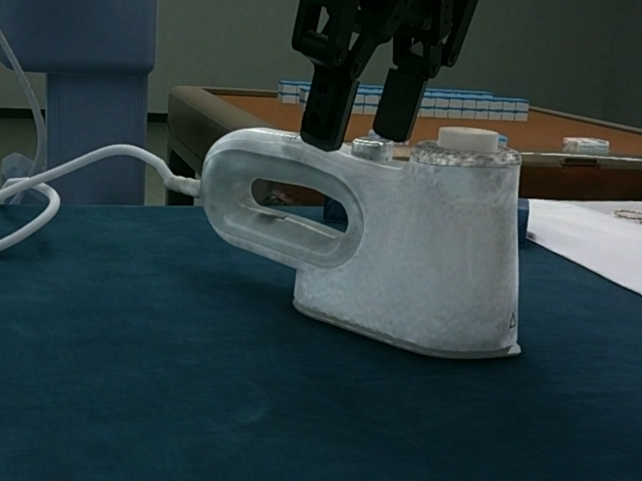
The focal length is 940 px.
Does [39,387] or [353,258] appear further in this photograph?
[353,258]

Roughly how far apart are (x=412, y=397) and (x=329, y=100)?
0.15 m

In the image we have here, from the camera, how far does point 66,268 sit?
22.04 inches

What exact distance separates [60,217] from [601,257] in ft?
1.30

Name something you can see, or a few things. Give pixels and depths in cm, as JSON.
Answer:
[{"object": "white steamer power cord", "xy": [162, 168], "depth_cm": 57.4}, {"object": "white handheld steamer", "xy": [439, 240], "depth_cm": 44.8}]

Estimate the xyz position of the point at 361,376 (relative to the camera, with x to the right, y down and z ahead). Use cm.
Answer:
(1.8, 6.1, 42.3)

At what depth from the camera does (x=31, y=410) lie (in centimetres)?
36.4

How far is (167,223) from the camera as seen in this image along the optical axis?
0.69 m

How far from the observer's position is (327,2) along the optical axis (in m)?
0.42

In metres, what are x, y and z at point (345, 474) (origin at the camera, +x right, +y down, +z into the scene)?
(0.009, 0.082, 0.330)

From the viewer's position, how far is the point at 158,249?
61.8 centimetres

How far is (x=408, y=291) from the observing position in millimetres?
454

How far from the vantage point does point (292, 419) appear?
37.2cm

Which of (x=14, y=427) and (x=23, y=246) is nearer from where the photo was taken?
(x=14, y=427)

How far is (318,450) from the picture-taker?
347mm

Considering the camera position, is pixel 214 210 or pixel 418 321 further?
pixel 214 210

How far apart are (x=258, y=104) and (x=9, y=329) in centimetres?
159.3

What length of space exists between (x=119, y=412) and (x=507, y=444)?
0.498ft
